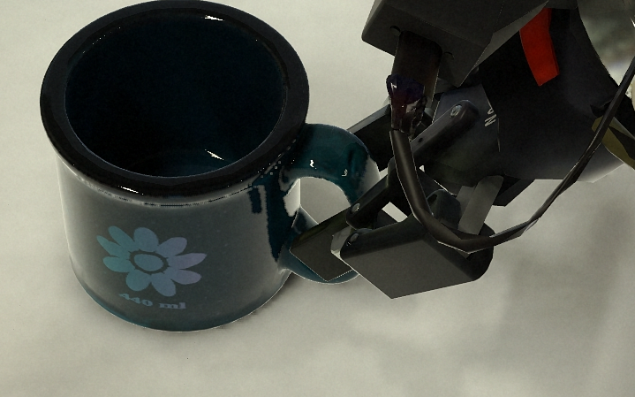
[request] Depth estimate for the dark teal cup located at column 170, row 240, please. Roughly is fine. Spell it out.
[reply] eighty-two centimetres
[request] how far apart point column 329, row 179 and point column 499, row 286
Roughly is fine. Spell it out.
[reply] ten centimetres
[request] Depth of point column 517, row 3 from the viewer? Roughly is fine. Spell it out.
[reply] sixty-eight centimetres
